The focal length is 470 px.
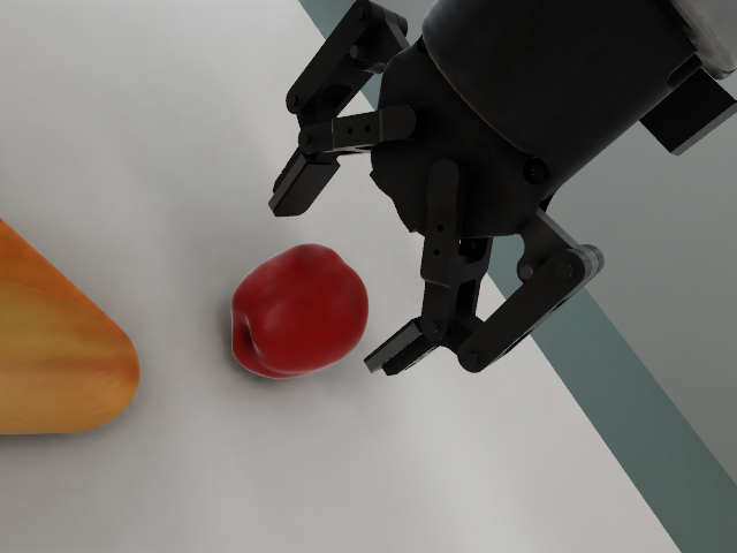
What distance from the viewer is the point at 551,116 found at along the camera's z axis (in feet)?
0.433

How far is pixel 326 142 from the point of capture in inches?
8.06

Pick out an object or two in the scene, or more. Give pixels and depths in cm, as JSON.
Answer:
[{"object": "red bell pepper", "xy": [294, 324], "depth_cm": 21.1}]

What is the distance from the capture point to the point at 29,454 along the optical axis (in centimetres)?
17.1

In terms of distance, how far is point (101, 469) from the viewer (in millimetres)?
181

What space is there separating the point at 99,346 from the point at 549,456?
1.026 feet

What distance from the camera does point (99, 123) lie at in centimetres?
28.4

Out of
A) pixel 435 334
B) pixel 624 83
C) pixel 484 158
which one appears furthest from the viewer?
pixel 435 334

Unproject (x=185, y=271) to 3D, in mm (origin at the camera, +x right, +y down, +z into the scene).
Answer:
(-99, -3, 257)

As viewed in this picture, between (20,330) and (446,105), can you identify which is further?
(446,105)

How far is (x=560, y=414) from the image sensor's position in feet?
1.276

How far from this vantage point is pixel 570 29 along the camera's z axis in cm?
11.9

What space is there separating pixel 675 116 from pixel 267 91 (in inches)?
13.19

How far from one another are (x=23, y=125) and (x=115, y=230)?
0.254ft

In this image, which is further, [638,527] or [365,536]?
[638,527]

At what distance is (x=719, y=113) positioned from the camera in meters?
0.170

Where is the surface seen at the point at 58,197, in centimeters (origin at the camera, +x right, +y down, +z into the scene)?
(-15.7, -4.0, 23.9)

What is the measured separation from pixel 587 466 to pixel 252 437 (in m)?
0.278
